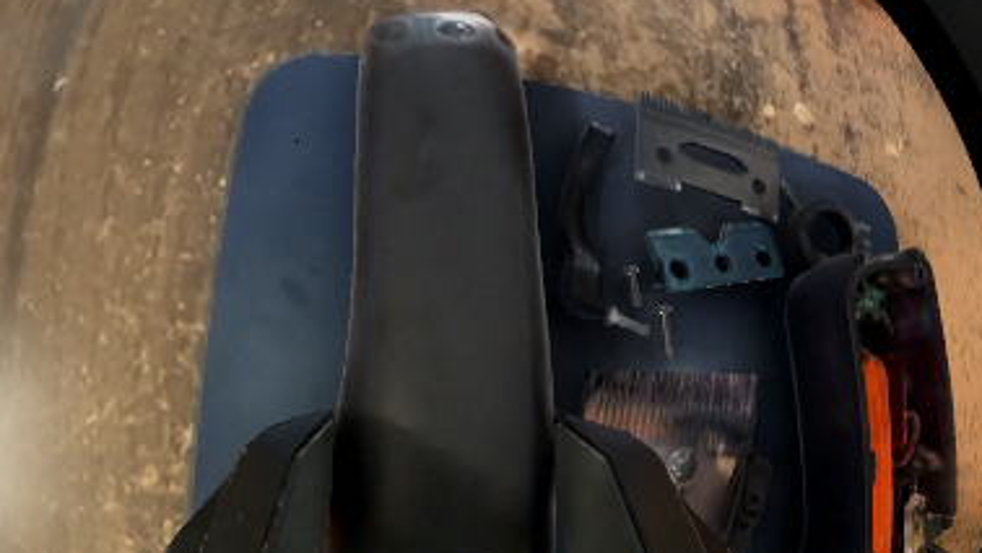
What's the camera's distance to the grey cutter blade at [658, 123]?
12.4 cm

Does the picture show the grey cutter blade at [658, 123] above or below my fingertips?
above

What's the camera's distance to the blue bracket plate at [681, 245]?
12.0 cm

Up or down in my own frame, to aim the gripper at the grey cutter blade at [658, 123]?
up

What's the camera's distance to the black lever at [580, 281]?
11.7 cm

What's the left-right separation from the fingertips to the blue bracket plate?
right by 5.2 cm

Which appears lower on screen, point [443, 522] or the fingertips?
point [443, 522]

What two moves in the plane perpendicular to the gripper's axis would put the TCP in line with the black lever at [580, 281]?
right by 2.7 cm, up by 2.0 cm

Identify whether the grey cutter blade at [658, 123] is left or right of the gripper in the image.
right

